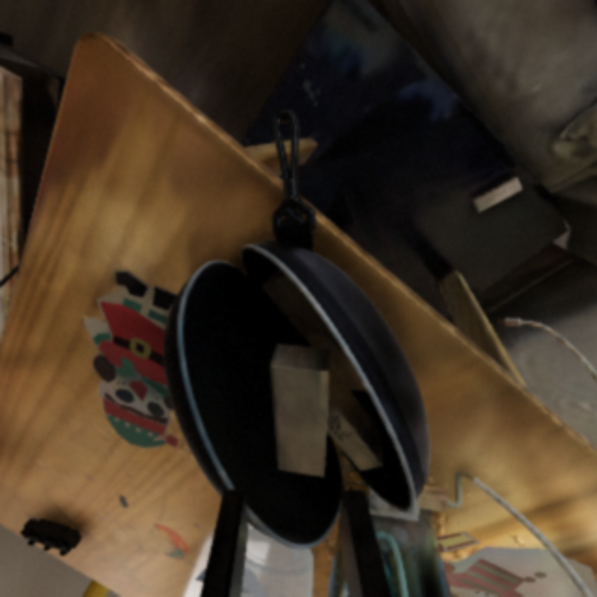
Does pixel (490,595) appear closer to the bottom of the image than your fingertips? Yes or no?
yes
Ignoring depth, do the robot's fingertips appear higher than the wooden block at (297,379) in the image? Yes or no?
no
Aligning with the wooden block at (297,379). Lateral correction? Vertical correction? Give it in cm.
0.2 centimeters to the right; 2.5 centimeters up
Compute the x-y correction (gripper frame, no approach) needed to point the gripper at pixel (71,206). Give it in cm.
12.5 centimeters to the left; 9.1 centimeters up
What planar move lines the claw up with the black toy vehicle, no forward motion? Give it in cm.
27.4 centimeters to the left; 29.0 centimeters down
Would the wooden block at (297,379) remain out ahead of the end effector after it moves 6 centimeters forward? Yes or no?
no
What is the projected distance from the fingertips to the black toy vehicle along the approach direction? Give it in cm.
18.1 centimeters
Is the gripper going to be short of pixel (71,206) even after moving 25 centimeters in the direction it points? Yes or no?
no
